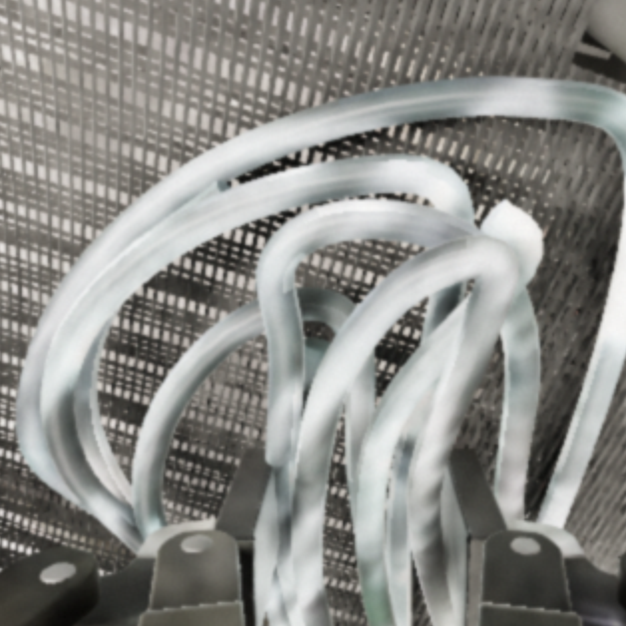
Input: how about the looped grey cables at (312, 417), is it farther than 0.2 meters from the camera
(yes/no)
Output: no
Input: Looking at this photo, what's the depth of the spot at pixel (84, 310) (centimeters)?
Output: approximately 13.1 centimeters
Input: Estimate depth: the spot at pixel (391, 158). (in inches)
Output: approximately 4.7 inches
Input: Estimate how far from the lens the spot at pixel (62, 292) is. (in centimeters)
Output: approximately 14.1 centimeters
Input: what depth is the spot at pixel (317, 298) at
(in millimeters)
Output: approximately 133 millimeters
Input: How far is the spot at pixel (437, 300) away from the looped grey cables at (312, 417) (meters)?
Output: approximately 0.032 meters
